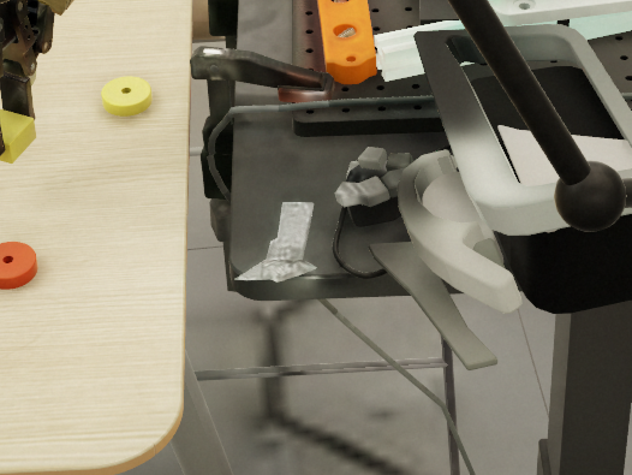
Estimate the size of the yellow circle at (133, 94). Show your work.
True size: about 3.6 cm
Edge pixels: (102, 100), (151, 92)
Apparent size = sqrt((151 - 102)^2 + (100 - 92)^2) = 50 px
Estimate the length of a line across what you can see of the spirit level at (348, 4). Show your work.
True size: about 3.7 cm
Edge pixels: (318, 8), (367, 2)
Apparent size = sqrt((367 - 318)^2 + (8 - 2)^2) = 49 px
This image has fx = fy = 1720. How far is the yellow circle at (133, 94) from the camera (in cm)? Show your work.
Distance from the camera = focal length * true size / apparent size = 1720 * 3.6 / 50 = 123.8 cm
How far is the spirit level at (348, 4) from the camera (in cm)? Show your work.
Distance from the camera = focal length * true size / apparent size = 1720 * 3.7 / 49 = 129.9 cm
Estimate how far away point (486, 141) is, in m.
1.07
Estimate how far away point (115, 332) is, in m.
1.07
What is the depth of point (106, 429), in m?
1.01
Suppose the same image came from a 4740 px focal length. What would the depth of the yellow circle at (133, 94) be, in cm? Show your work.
Distance from the camera = focal length * true size / apparent size = 4740 * 3.6 / 50 = 341.3 cm
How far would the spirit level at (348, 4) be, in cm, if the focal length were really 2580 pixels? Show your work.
Distance from the camera = focal length * true size / apparent size = 2580 * 3.7 / 49 = 194.8 cm
